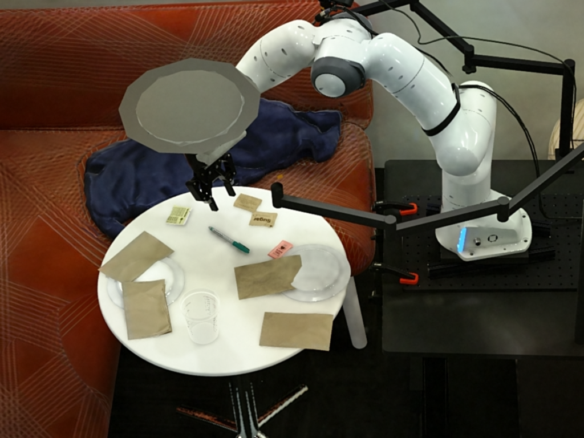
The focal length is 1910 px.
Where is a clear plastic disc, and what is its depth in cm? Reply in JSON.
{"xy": [316, 267], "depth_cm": 458.6}
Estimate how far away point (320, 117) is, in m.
5.305
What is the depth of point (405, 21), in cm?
529.4
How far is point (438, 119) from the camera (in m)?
4.169
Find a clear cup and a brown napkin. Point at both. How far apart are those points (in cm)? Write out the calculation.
Clear cup: pixel (206, 328), depth ~ 440.6 cm
Brown napkin: pixel (291, 331), depth ~ 446.6 cm
Gap in the image plane ~ 19.6 cm
Depth gap = 446.6 - 440.6 = 6.0 cm
Total distance = sqrt(gap in the image plane**2 + depth gap**2) = sqrt(19.6**2 + 6.0**2) = 20.5 cm
